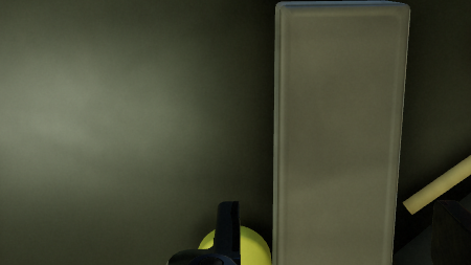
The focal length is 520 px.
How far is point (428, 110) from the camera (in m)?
0.217
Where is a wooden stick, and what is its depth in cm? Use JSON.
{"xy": [424, 197], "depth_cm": 22.0}
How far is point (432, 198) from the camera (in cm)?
21.9
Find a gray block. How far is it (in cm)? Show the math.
Location: (333, 68)
Opposite edges: (273, 148), (400, 149)
Apparent size = sqrt((400 - 273)**2 + (149 - 148)**2) = 127 px
Real size ~ 4.7 cm
Depth = focal length * real size / apparent size = 520 * 4.7 / 127 = 19.2 cm
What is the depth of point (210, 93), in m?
0.219
